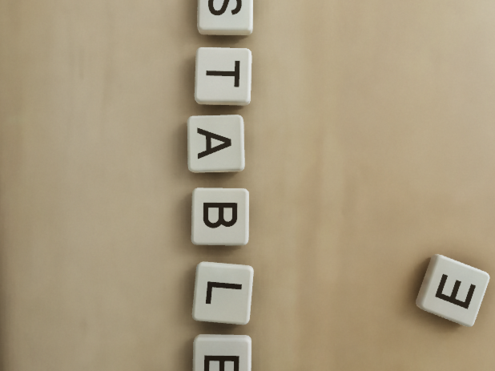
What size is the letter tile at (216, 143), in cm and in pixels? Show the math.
True span ≈ 1.9 cm
Edges: (187, 144), (244, 143)
Span in the image = √((244 - 187)² + (144 - 143)²) = 57 px
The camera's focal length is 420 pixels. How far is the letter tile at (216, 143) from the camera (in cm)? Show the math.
Distance = focal length · true span / span in the image = 420 · 1.9 / 57 = 14.0 cm
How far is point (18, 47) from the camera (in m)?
0.15
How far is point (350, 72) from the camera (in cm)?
14.5
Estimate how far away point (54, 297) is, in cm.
14.1
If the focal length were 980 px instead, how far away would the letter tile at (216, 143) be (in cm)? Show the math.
Distance = focal length · true span / span in the image = 980 · 1.9 / 57 = 32.7 cm
